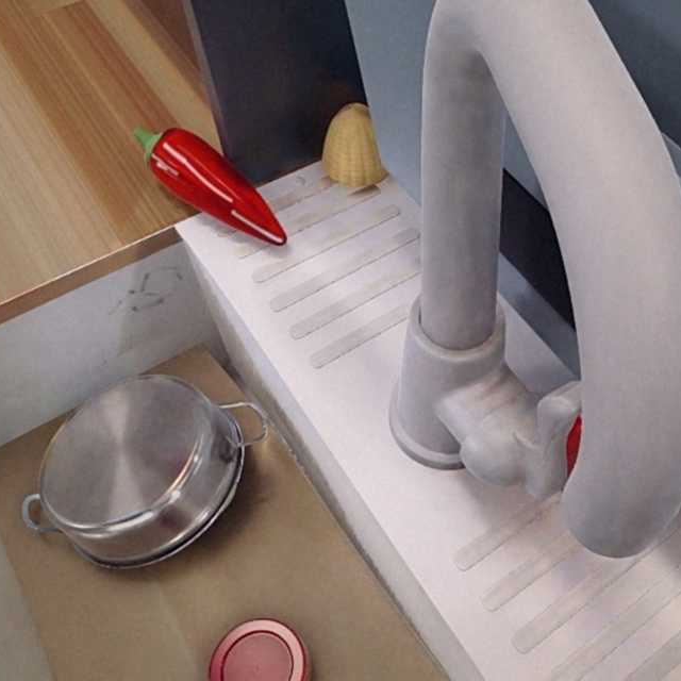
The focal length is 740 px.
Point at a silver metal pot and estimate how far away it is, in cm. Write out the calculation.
Location: (158, 495)
Opposite edges: (91, 561), (189, 383)
Apparent span = √((189 − 91)² + (561 − 383)²) = 203 px
Physical span ≈ 9.8 cm
Depth = focal length × physical span ÷ apparent span = 740 × 9.8 ÷ 203 = 35.7 cm
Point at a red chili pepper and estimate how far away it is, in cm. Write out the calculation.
Location: (197, 179)
Opposite edges: (193, 206), (230, 162)
Apparent span = √((230 − 193)² + (206 − 162)²) = 57 px
Physical span ≈ 2.8 cm
Depth = focal length × physical span ÷ apparent span = 740 × 2.8 ÷ 57 = 36.4 cm
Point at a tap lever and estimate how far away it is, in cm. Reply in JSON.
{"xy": [526, 442], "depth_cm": 24.2}
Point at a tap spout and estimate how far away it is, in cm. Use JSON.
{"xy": [616, 219], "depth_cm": 9.1}
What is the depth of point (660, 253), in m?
0.090
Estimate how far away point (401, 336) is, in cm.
33.7
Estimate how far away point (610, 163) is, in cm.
9.2
